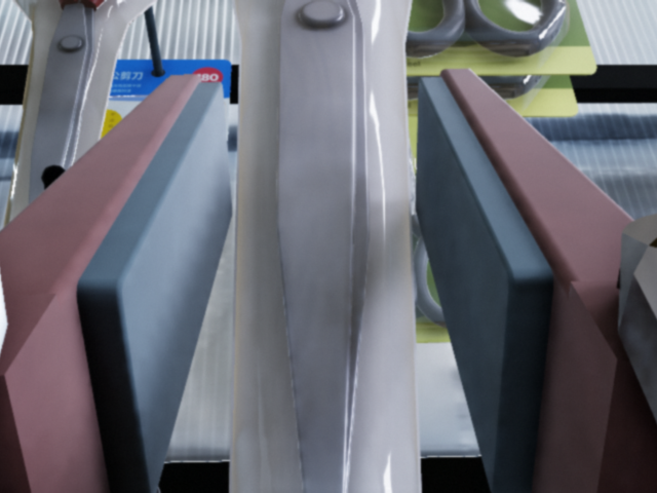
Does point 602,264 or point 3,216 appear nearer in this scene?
point 602,264

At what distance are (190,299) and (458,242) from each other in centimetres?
2.7

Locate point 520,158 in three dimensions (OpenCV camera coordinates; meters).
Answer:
(0.018, -0.008, 0.073)

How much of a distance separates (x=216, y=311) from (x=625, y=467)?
419 millimetres

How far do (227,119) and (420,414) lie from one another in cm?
18.9

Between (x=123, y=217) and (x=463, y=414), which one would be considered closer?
(x=123, y=217)

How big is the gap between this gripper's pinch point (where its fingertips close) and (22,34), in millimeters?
543

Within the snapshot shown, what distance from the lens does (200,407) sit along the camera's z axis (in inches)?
16.59

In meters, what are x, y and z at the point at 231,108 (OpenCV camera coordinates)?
(-0.066, -0.094, 0.548)

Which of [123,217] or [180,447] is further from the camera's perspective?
[180,447]

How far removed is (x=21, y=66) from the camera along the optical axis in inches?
18.61

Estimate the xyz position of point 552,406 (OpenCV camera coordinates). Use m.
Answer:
(0.015, 0.011, 0.055)

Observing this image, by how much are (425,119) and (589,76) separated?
0.418 metres

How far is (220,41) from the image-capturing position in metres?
0.587

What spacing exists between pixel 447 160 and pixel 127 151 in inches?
1.25

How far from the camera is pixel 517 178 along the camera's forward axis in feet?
0.224

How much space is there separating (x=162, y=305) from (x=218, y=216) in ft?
0.114

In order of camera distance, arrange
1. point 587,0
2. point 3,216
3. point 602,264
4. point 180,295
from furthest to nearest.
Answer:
1. point 587,0
2. point 3,216
3. point 180,295
4. point 602,264

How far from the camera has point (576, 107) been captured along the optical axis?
0.879ft

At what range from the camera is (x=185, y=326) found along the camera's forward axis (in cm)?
7.7

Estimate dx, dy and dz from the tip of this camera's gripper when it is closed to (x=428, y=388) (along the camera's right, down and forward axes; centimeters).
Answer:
(5.5, 9.0, 32.1)

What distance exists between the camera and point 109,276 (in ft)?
0.180

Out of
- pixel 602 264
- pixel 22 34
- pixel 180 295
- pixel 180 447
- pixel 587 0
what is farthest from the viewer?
pixel 587 0

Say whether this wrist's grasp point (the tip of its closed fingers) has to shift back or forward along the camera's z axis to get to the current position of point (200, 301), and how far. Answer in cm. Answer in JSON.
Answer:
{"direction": "back", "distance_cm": 2.4}

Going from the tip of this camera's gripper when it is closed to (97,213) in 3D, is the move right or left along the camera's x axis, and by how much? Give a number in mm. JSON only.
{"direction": "left", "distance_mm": 17}

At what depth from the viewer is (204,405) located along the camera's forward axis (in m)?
0.422

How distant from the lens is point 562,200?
0.208ft
